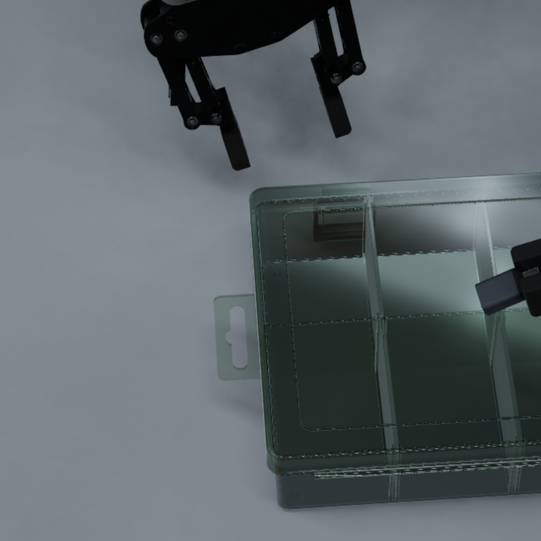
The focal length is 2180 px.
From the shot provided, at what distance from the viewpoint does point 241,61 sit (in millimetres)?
1026

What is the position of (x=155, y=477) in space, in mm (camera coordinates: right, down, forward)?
(-47, 84, 890)

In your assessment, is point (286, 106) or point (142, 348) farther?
point (286, 106)

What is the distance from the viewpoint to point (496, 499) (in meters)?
0.880

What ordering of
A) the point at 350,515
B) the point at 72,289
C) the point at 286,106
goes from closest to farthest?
1. the point at 350,515
2. the point at 72,289
3. the point at 286,106

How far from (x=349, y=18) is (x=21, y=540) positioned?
257 mm

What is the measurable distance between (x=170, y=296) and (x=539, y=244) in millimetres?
171

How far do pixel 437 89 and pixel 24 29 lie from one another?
0.199 metres

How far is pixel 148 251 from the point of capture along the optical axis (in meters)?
0.959

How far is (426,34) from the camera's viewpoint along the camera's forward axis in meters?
1.034

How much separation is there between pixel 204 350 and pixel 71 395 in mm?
60

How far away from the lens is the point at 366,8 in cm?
104.5

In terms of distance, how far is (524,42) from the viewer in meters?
1.030

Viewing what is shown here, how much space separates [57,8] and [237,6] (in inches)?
6.48

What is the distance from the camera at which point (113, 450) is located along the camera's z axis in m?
0.897

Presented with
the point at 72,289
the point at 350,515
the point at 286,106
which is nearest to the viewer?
the point at 350,515

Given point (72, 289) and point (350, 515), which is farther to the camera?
point (72, 289)

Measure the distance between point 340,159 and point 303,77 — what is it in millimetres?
53

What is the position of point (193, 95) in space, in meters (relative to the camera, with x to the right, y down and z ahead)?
(-0.036, -0.081, 1.013)

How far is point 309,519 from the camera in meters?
0.876

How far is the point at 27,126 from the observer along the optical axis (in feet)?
3.294

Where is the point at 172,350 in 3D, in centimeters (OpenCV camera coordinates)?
(-4.2, 3.4, 92.7)

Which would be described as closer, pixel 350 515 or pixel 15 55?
pixel 350 515
